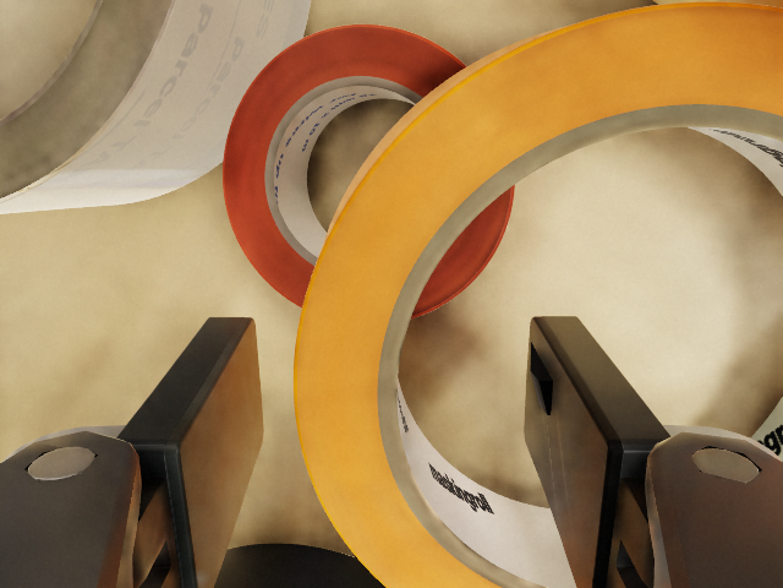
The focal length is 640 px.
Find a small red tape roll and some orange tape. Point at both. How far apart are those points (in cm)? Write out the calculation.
Small red tape roll: at (259, 167), depth ≈ 11.5 cm
Orange tape: at (416, 495), depth ≈ 9.8 cm
Difference in the image plane ≈ 6.0 cm
Depth difference = 11.5 − 9.8 = 1.7 cm
Distance = √(difference in the image plane² + depth difference²) = √(6.0² + 1.7²) = 6.2 cm
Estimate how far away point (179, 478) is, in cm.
6.3
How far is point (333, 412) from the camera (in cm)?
9.3
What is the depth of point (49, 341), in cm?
15.4
